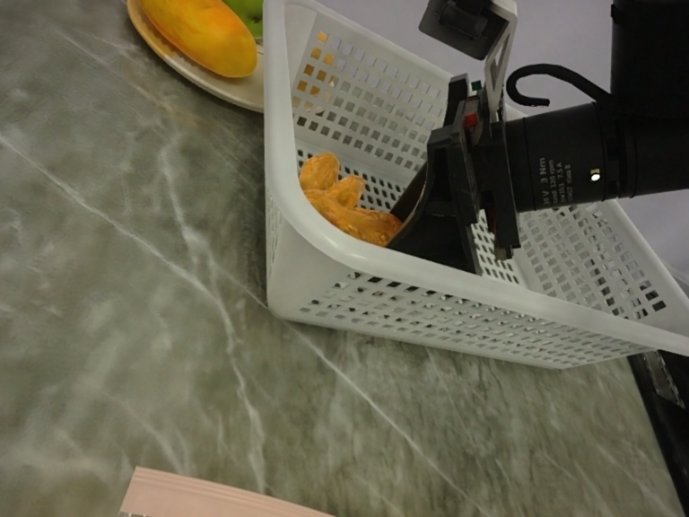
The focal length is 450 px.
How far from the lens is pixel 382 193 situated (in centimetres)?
43.7

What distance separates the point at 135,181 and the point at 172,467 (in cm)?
17.9

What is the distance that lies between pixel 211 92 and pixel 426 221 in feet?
0.760

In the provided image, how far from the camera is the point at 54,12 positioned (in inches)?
14.13

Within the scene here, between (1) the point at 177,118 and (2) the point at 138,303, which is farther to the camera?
(1) the point at 177,118

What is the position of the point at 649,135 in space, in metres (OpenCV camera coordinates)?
(0.154, -0.062, 0.229)

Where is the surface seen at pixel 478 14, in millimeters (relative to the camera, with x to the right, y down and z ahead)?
(67, -122, 226)

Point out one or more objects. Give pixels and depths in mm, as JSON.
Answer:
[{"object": "white plastic basket", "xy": [318, 263], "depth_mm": 213}, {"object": "orange yellow mango", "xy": [217, 25], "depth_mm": 369}]

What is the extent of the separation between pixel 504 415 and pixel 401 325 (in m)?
0.116

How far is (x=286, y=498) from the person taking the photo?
217 mm

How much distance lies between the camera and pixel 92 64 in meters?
0.343

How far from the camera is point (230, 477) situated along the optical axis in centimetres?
21.0

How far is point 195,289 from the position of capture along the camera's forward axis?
0.867 feet

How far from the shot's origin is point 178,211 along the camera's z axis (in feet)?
0.967

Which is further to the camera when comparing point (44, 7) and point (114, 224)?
point (44, 7)

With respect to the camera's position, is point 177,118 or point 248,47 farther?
point 248,47

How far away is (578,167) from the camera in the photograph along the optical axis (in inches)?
9.61

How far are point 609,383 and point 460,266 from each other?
274mm
